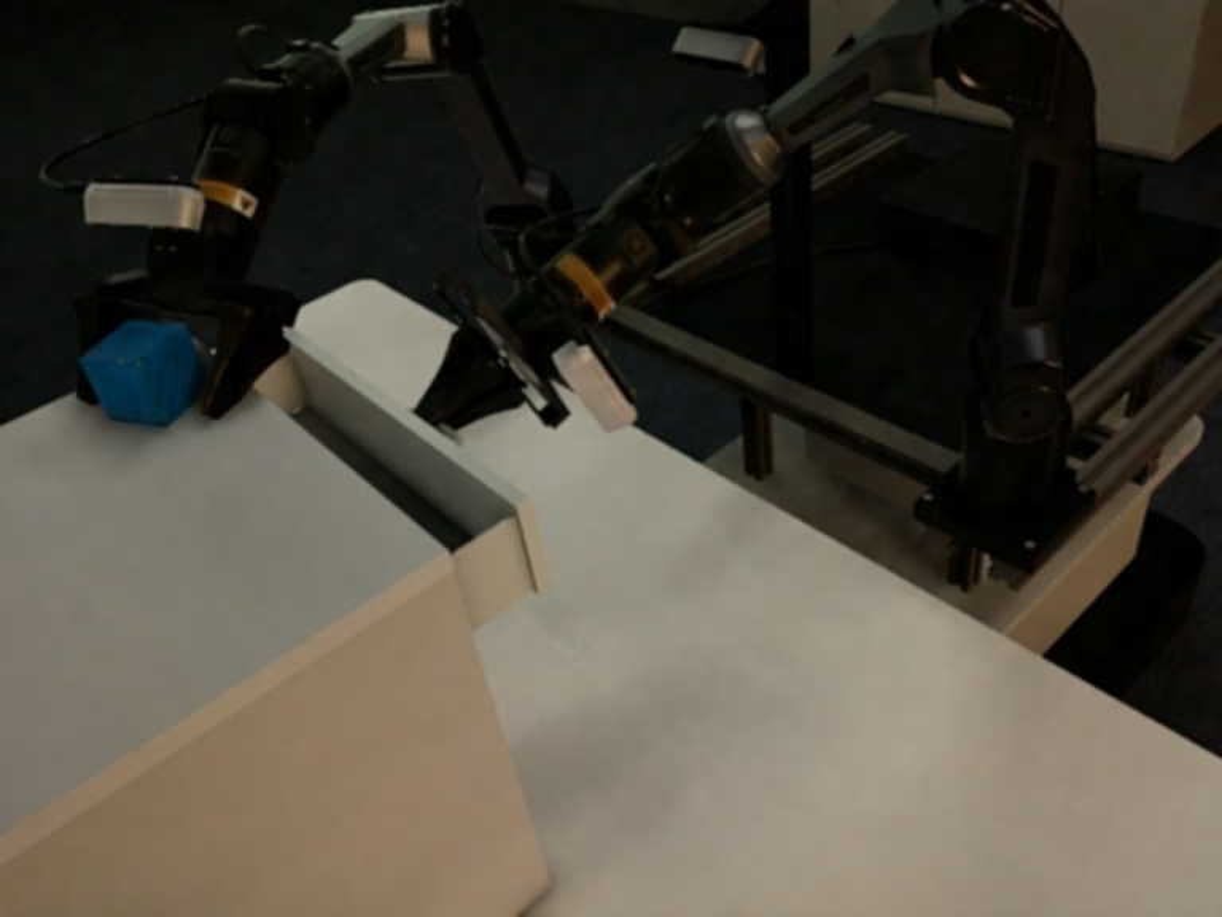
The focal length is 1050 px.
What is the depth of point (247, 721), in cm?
52.6
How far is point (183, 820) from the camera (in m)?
0.525
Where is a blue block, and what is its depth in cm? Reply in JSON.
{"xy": [123, 373], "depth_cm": 67.8}
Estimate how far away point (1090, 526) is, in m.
1.371
